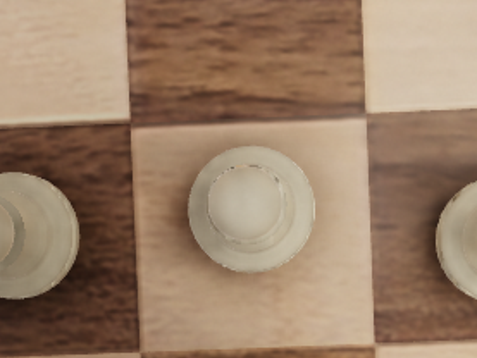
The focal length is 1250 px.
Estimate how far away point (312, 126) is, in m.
0.159
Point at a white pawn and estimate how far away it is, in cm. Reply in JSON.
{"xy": [248, 186], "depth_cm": 13.5}
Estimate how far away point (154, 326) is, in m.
0.161
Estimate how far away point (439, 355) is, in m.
0.160
